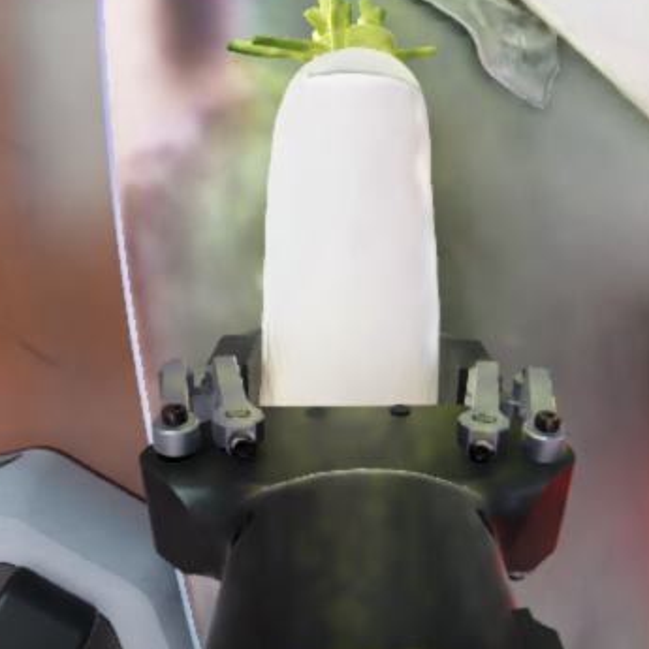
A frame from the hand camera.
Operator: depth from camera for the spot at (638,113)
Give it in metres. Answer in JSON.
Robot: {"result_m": 0.328}
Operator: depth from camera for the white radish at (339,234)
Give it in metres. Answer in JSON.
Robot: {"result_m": 0.189}
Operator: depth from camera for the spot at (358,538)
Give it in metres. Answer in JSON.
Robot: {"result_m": 0.075}
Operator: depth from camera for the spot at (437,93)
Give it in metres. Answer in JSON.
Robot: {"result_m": 0.294}
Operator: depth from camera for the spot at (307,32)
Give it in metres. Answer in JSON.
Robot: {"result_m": 0.280}
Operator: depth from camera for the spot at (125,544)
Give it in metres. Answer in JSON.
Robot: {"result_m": 0.761}
